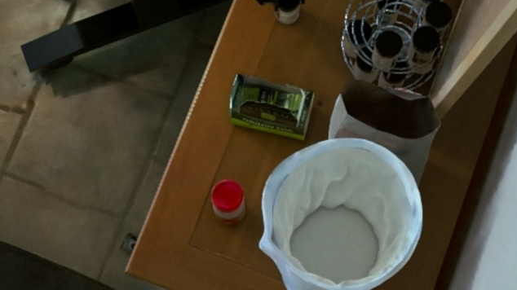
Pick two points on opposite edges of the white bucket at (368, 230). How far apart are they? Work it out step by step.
Physical span ≈ 24.2 cm
Opposite edges: (262, 214), (422, 214)
Apparent span = 422 - 262 = 160 px
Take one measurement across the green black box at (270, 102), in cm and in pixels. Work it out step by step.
Physical span ≈ 8.7 cm
Opposite edges: (264, 131), (275, 83)
Apparent span = √((275 - 264)² + (131 - 83)²) = 49 px
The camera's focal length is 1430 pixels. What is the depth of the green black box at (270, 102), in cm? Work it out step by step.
Depth = focal length × physical span / apparent span = 1430 × 8.7 / 49 = 253.9 cm
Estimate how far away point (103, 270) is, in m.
3.32
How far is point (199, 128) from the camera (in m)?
2.52
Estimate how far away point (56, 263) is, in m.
3.31
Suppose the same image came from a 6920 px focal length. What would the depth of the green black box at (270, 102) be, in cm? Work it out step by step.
Depth = focal length × physical span / apparent span = 6920 × 8.7 / 49 = 1228.7 cm
